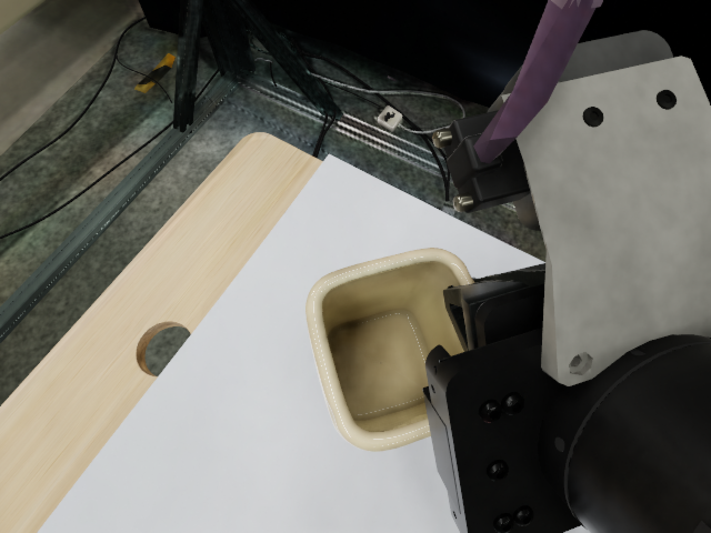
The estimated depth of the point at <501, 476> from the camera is 0.10 m.
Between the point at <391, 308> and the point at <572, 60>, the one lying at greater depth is the point at <391, 308>.
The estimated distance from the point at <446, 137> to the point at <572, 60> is 0.04 m.
